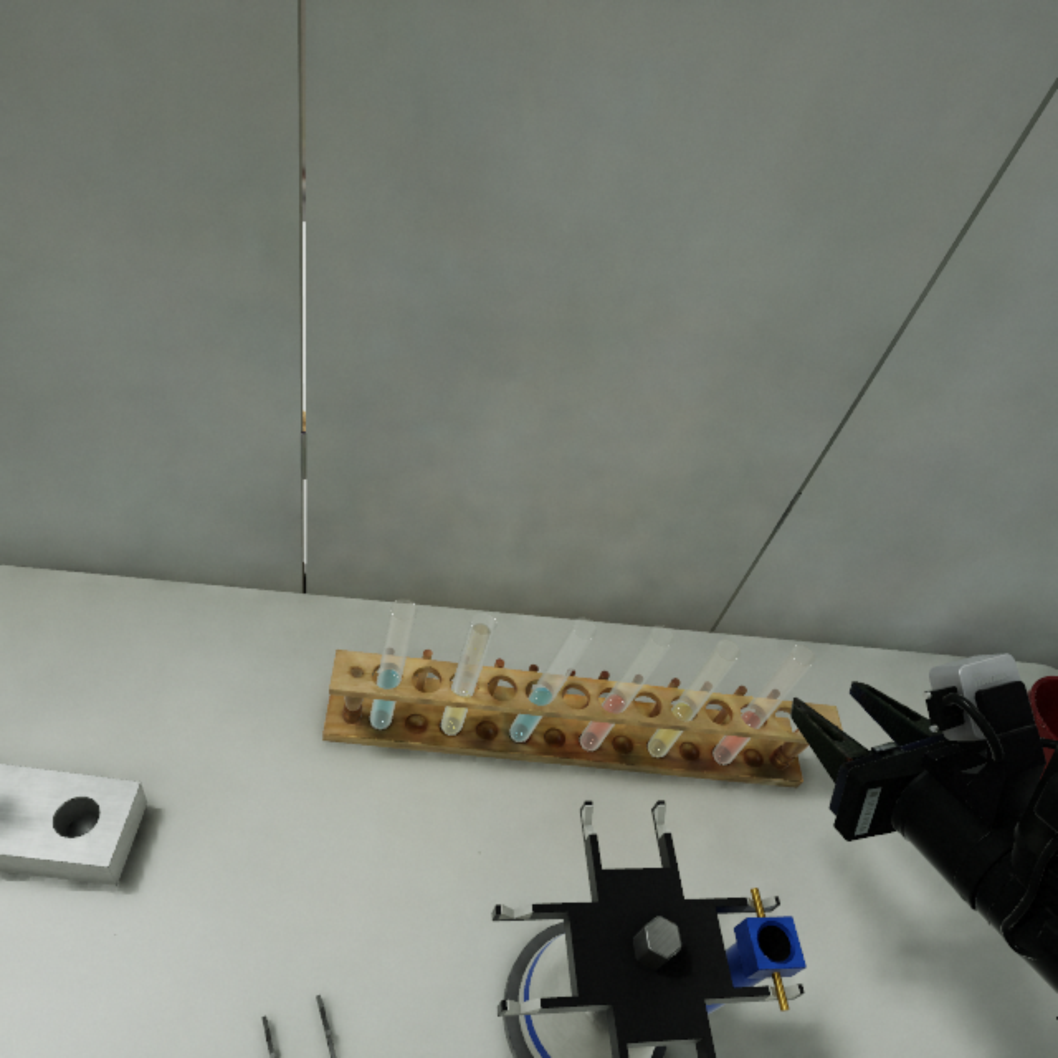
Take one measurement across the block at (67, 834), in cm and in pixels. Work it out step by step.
Real span ≈ 6.8 cm
Edge pixels: (62, 879), (74, 774)
Span in pixels = sqrt((74 - 62)^2 + (879 - 774)^2) = 106 px
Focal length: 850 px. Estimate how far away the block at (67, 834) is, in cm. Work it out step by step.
Depth = focal length * real span / span in pixels = 850 * 6.8 / 106 = 54.5 cm
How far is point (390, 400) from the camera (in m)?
0.609
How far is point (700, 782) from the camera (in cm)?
72.3
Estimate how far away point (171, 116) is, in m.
0.456
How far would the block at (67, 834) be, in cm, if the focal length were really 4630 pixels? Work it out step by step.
Depth = focal length * real span / span in pixels = 4630 * 6.8 / 106 = 297.0 cm
